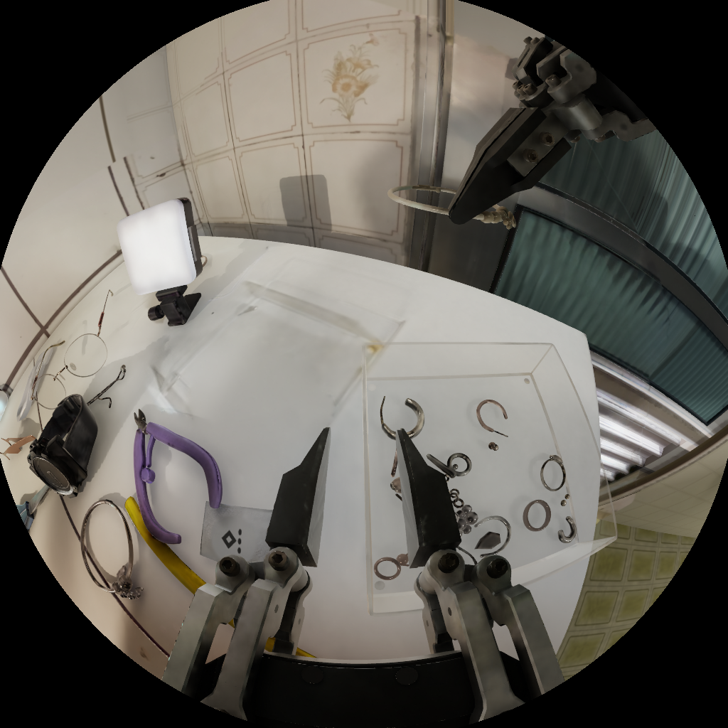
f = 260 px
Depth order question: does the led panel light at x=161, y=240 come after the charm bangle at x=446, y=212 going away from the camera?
Yes.
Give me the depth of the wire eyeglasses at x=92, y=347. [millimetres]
I'd say 149 millimetres.
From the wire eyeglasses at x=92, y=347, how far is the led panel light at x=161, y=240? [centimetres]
Best guess: 13.0 centimetres.
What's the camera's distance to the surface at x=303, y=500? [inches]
Roughly 2.8 inches.
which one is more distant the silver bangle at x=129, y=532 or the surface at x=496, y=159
The silver bangle at x=129, y=532, it's more distant.
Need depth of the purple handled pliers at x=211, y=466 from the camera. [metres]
I'd estimate 0.116 metres.
